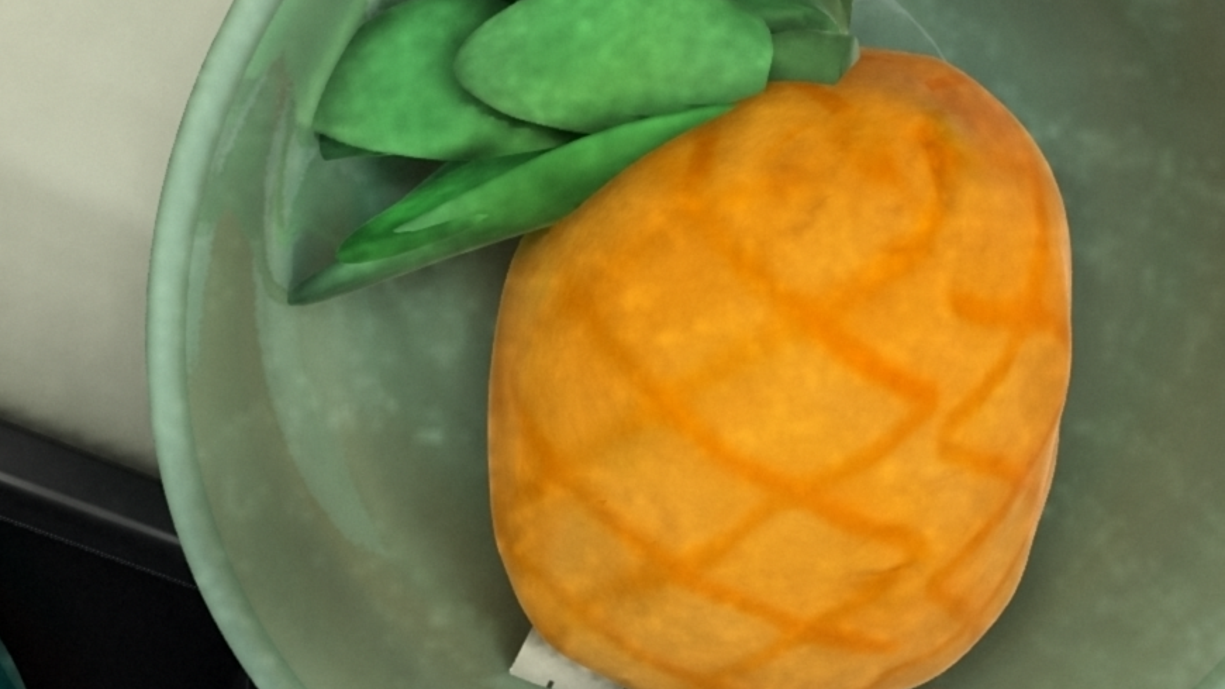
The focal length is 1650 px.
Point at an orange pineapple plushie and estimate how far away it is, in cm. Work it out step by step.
Pixel: (704, 317)
Opposite edges: (488, 400), (1016, 119)
Apparent span = sqrt((1016 - 488)**2 + (400 - 119)**2) = 598 px
Real span ~ 8.0 cm
Depth = focal length * real span / apparent span = 1650 * 8.0 / 598 = 22.1 cm
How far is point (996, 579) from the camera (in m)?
0.229
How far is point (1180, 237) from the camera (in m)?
0.246
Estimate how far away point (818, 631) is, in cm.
21.9
